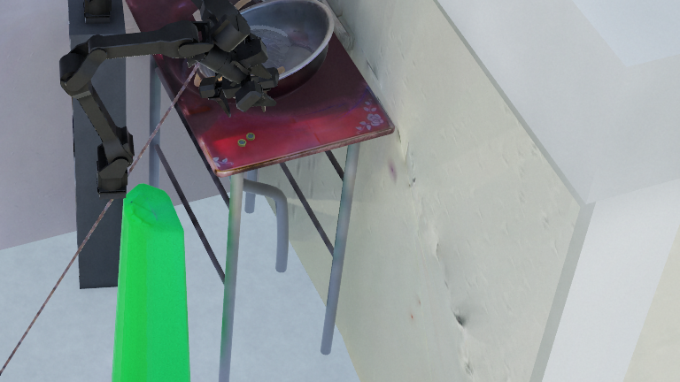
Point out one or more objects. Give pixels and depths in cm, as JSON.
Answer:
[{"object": "tall bright green container", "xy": [160, 255], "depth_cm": 402.7}]

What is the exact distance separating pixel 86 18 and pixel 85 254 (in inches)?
34.02

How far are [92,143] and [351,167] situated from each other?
2.427 ft

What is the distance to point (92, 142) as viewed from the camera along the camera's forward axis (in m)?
4.357

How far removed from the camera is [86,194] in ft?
14.753

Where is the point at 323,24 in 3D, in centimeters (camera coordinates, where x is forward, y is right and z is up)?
(405.6, -4.1, 42.2)

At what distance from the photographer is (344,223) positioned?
14.082ft

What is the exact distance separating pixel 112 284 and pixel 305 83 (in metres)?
1.147

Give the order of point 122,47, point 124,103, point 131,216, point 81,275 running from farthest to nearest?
point 81,275
point 124,103
point 131,216
point 122,47

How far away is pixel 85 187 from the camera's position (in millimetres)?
4478

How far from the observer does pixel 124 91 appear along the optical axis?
166.92 inches

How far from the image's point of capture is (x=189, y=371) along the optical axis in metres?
4.329

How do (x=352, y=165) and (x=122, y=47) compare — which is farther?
(x=352, y=165)

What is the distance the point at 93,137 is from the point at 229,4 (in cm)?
81.5

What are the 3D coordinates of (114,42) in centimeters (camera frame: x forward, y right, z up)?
(338.3, -47.5, 31.4)

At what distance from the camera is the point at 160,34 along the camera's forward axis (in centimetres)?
339.6

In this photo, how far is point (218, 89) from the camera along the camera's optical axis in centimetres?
379.3

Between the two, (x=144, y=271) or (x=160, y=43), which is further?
(x=144, y=271)
